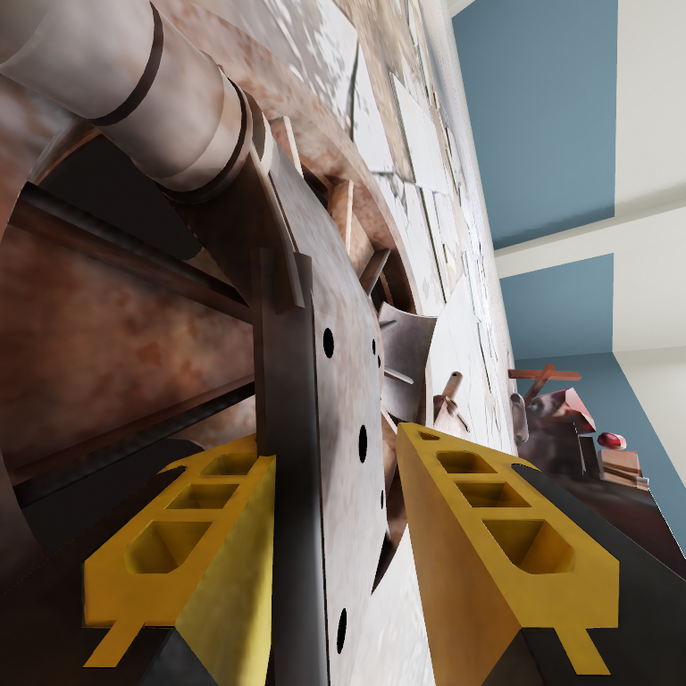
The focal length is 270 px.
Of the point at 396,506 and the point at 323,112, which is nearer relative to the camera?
the point at 323,112

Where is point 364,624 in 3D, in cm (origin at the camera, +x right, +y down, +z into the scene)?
(1.1, 13.7, 13.2)

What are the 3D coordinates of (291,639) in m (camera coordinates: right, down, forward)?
(-0.013, 0.075, 0.069)

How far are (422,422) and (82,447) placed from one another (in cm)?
23.0

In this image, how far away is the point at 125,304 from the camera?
3.43 inches

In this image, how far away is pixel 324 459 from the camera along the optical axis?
79mm

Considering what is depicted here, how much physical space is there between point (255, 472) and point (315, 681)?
61 millimetres

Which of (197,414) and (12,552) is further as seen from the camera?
(197,414)

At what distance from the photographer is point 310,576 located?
0.237ft

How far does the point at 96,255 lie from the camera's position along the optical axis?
0.080m

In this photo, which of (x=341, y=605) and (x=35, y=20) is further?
(x=341, y=605)

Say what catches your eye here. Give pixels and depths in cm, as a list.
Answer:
- rusty metal bracket [332, 505]: 8.3 cm

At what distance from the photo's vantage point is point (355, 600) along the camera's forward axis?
9.9 cm

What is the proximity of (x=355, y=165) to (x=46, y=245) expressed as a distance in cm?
18.3

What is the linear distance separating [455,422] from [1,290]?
16.47 inches

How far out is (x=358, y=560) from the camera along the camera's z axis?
0.106 meters

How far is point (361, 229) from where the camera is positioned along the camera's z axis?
23.8cm

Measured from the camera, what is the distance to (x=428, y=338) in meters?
0.265
